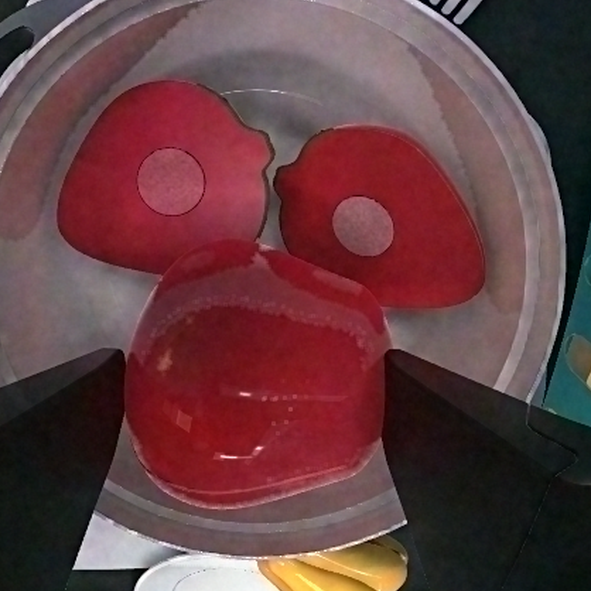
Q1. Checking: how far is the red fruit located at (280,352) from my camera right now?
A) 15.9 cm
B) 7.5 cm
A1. B) 7.5 cm

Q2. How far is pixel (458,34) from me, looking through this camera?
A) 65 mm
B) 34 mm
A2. A) 65 mm

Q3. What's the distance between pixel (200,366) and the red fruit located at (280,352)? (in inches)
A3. 0.5 in

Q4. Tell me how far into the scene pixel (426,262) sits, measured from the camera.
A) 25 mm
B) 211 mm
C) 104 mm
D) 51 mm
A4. C) 104 mm

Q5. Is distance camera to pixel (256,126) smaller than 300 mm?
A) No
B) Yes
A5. B) Yes

